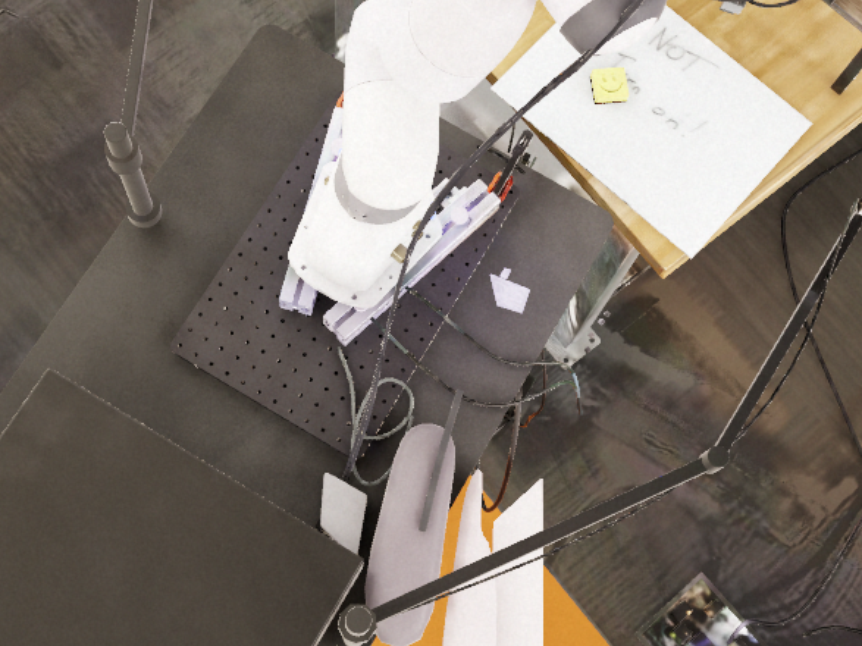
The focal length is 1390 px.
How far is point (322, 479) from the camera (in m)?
1.863
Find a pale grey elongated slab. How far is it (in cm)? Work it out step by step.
Position in the image: (411, 496)
Edges: (384, 494), (449, 504)
Span in the image = sqrt((449 - 384)**2 + (504 - 494)**2) = 66 px
Real span ~ 8.5 cm
Depth = focal length * real span / span in the image = 1390 * 8.5 / 66 = 179.0 cm
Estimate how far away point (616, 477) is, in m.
2.698
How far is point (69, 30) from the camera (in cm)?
293.3
